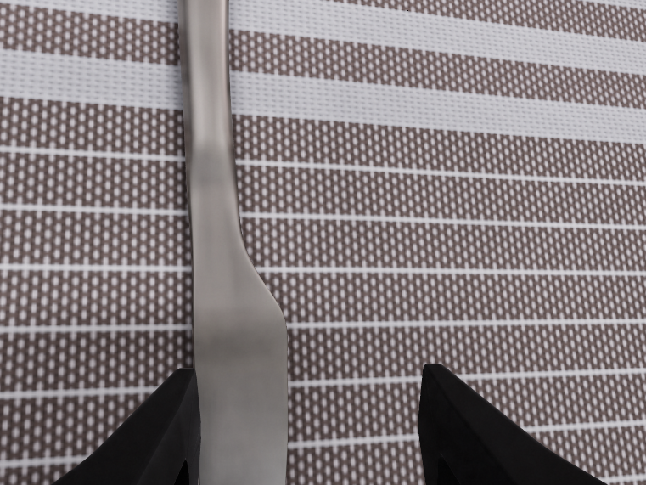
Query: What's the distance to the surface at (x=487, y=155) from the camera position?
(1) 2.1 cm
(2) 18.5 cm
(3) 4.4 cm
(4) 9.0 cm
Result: (2) 18.5 cm
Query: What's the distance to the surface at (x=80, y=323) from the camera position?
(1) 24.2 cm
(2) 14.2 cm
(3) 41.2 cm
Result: (2) 14.2 cm
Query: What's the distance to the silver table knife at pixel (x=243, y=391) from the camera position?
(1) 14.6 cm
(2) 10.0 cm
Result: (1) 14.6 cm
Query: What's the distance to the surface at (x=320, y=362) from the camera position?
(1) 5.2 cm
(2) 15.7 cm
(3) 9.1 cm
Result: (2) 15.7 cm
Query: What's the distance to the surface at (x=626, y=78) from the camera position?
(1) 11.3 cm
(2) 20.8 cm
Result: (2) 20.8 cm
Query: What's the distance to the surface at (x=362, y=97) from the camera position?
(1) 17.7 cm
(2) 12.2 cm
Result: (1) 17.7 cm
